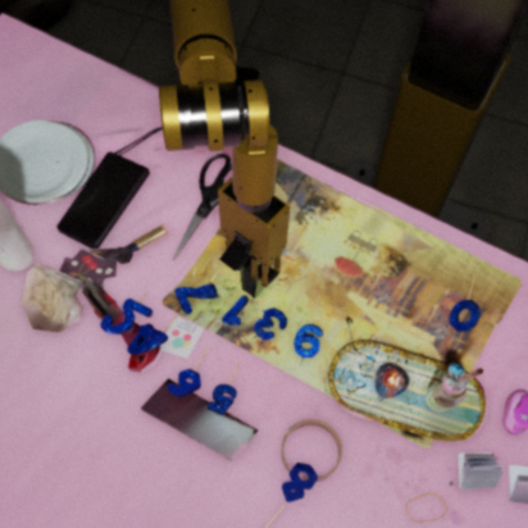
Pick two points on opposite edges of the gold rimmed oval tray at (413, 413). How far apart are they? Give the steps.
True size ≈ 24.2 cm
Edges: (329, 367), (485, 414)
Size in the image = sqrt((485 - 329)^2 + (414 - 367)^2) = 163 px
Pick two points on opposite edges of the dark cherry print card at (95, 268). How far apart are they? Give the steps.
True size ≈ 8.8 cm
Edges: (60, 268), (116, 268)
Size in the image = 116 - 60 = 56 px
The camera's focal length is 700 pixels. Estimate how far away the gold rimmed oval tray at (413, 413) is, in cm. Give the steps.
Distance = focal length * true size / size in the image = 700 * 24.2 / 163 = 103.9 cm
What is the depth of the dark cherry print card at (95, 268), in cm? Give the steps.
Distance = focal length * true size / size in the image = 700 * 8.8 / 56 = 110.0 cm
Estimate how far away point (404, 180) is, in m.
1.501
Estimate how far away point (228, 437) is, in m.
1.011
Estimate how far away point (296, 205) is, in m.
1.163
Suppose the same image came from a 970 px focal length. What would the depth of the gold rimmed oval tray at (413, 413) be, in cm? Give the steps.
Distance = focal length * true size / size in the image = 970 * 24.2 / 163 = 144.0 cm
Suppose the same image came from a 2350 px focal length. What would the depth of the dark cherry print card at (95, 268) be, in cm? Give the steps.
Distance = focal length * true size / size in the image = 2350 * 8.8 / 56 = 369.3 cm
